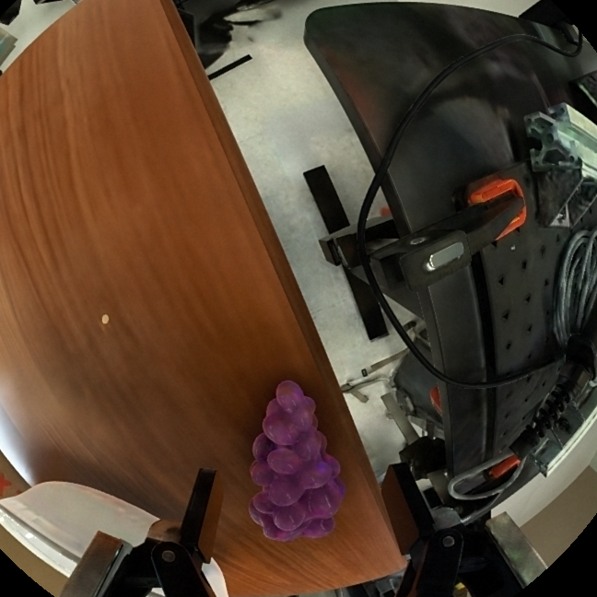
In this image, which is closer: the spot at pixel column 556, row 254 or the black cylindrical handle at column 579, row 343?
The black cylindrical handle at column 579, row 343.

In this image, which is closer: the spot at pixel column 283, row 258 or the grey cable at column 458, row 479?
The spot at pixel column 283, row 258.

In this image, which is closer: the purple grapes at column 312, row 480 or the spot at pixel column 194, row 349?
The purple grapes at column 312, row 480.

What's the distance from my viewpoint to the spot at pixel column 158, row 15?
5.8 centimetres.

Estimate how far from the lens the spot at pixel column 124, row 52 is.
6.2 centimetres.

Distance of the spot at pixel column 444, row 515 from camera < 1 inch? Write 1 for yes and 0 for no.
0

